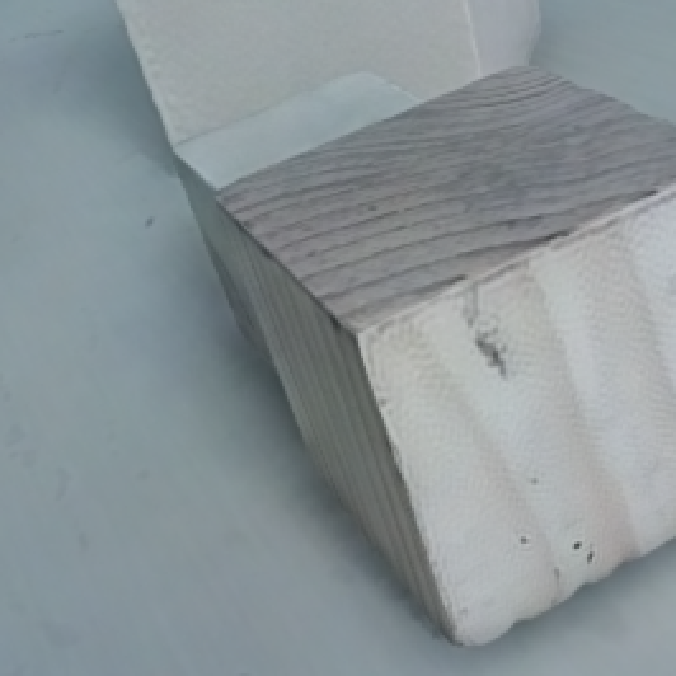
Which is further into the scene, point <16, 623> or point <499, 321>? Point <16, 623>
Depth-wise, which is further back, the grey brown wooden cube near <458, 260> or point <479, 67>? Point <479, 67>
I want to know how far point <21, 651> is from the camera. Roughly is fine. 7 inches
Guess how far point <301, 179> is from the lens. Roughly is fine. 6 inches
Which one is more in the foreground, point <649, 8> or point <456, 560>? Point <456, 560>
